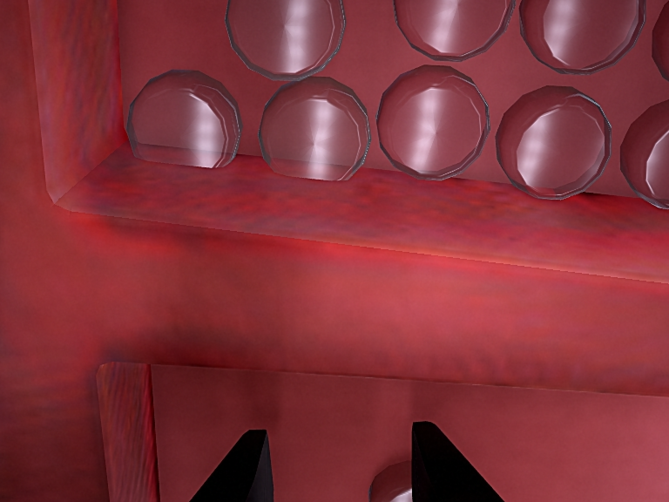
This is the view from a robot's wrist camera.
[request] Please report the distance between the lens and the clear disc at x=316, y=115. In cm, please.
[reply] 9.6
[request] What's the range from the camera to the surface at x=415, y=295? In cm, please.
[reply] 8.7
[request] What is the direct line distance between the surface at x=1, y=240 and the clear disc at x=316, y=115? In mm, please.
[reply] 39
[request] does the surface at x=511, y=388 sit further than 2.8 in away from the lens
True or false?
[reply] true
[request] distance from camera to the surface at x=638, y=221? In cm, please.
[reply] 9.9
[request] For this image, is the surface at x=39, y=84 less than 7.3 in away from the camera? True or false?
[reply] true
